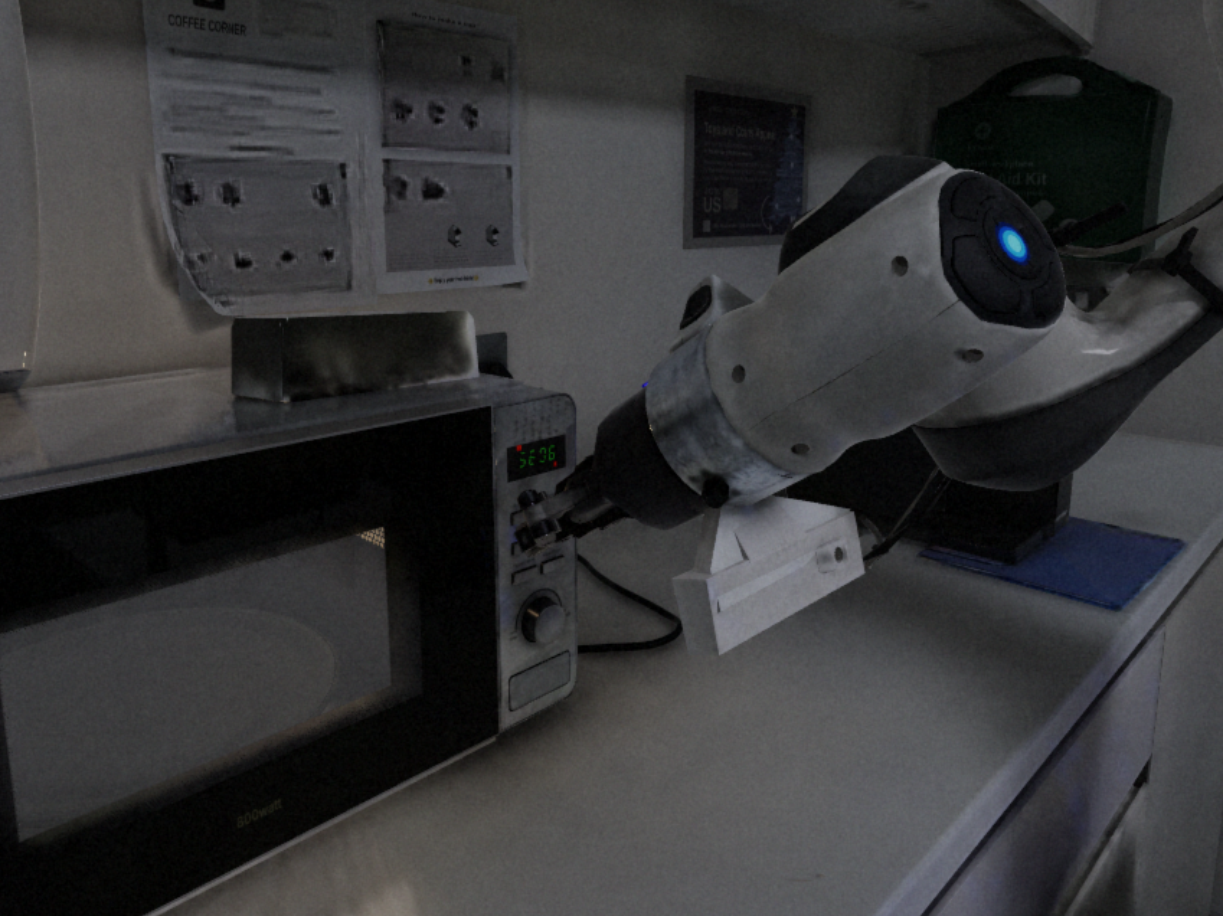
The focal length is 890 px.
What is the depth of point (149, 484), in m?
0.45
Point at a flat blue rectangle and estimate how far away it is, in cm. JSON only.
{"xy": [1078, 555], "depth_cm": 97.7}
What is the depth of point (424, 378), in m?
0.67
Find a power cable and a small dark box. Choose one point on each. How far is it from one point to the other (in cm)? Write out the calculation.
Power cable: pixel (660, 609), depth ≈ 85.0 cm
Small dark box: pixel (357, 356), depth ≈ 63.2 cm
Gap in the image plane ≈ 33.7 cm
Depth gap = 85.0 − 63.2 = 21.8 cm
Total distance = √(gap in the image plane² + depth gap²) = √(33.7² + 21.8²) = 40.1 cm
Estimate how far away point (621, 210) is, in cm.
112.3
